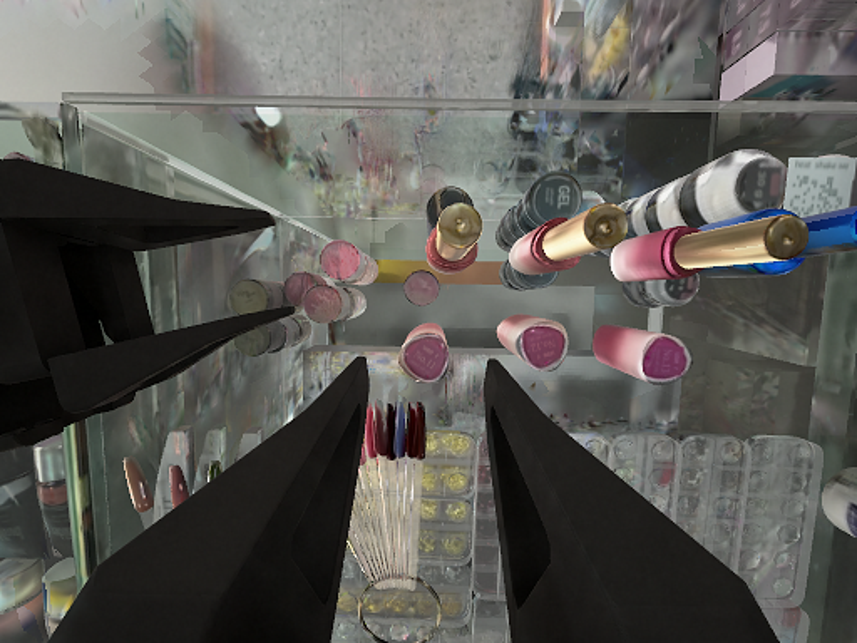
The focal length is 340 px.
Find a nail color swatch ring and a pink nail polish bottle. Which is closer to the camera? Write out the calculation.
Nail color swatch ring: pixel (389, 518), depth ≈ 21.9 cm
Pink nail polish bottle: pixel (521, 258), depth ≈ 18.2 cm
Depths: 18.2 < 21.9
Closer: pink nail polish bottle
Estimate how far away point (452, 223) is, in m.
0.117
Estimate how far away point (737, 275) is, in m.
0.186
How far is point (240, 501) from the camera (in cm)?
5.4
